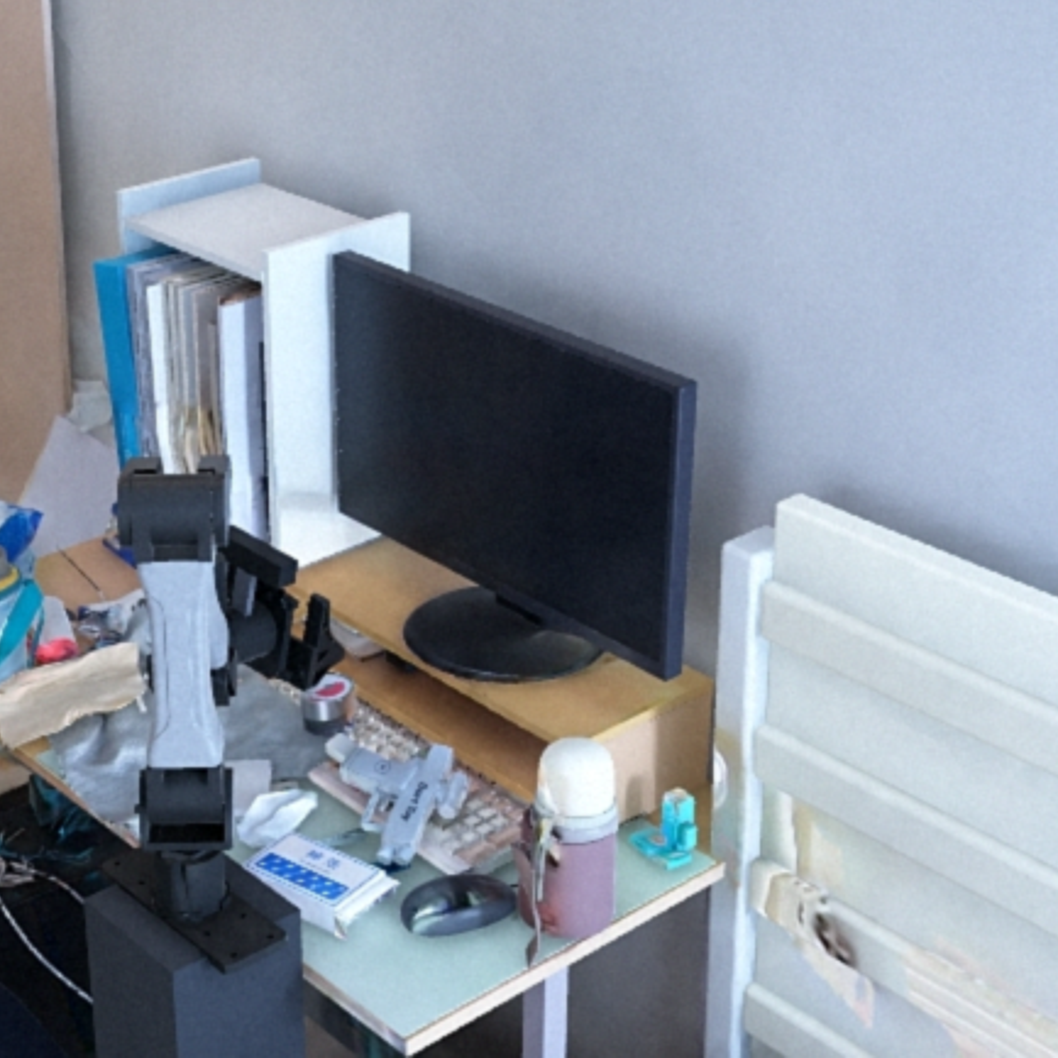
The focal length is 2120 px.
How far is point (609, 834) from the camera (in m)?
1.91
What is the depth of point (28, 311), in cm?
295.0
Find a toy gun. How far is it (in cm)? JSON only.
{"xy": [414, 790], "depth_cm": 207.7}
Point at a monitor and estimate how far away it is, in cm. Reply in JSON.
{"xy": [531, 509], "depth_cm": 208.3}
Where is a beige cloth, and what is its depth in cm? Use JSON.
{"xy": [40, 700], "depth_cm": 232.6}
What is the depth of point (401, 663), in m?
2.29
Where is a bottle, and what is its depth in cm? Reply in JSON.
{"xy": [560, 883], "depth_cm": 190.9}
